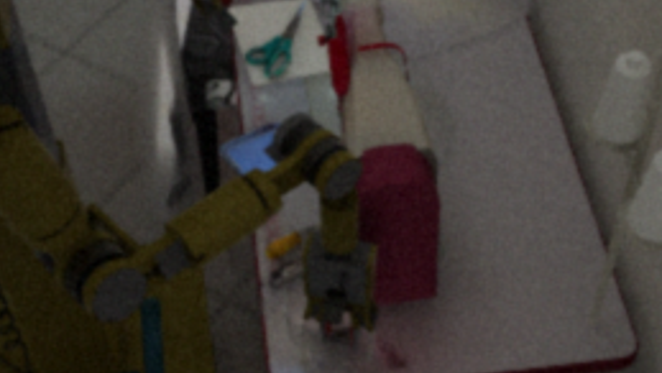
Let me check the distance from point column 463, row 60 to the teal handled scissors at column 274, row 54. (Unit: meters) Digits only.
0.34
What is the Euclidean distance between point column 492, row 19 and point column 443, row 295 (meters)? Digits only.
0.62
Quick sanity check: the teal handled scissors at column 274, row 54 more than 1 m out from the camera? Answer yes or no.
Yes
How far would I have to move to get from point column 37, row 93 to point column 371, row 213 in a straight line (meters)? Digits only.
0.54
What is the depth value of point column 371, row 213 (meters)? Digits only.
1.59
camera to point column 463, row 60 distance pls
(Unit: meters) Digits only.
2.08
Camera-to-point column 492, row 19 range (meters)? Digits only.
2.13
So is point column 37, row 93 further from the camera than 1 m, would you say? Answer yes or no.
Yes
